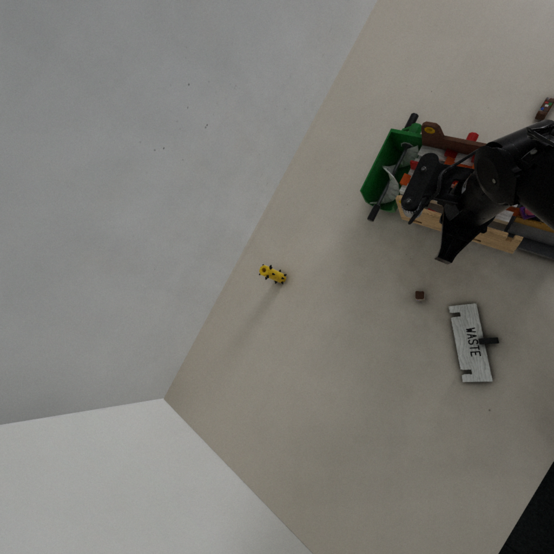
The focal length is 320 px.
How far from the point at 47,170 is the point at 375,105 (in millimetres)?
662

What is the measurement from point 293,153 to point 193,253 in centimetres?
35.5

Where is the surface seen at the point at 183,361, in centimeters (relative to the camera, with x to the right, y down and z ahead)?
(-24.0, 21.7, 83.2)

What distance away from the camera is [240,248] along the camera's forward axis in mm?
808

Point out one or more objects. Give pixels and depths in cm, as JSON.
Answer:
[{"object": "tan wall", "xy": [505, 241], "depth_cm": 49.3}, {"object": "auger", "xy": [410, 154], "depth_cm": 62.4}, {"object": "brown wall", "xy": [455, 147], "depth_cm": 55.0}]

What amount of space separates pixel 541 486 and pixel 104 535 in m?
1.290

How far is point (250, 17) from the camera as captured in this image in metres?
0.543

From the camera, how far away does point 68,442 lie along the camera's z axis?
559mm

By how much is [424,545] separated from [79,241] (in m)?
0.744

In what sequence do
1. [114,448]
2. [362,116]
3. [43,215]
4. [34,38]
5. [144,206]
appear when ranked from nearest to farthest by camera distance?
[34,38] → [43,215] → [144,206] → [114,448] → [362,116]

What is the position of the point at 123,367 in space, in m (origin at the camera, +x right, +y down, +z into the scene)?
(-0.320, 0.188, 0.675)

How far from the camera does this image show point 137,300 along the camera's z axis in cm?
62.4

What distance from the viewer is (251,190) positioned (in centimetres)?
74.2

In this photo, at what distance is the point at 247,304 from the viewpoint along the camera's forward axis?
0.784 m

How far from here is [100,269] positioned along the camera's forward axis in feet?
1.753

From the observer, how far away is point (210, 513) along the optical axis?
0.579 m

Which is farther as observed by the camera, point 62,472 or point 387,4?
point 387,4

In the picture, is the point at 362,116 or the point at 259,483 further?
the point at 362,116
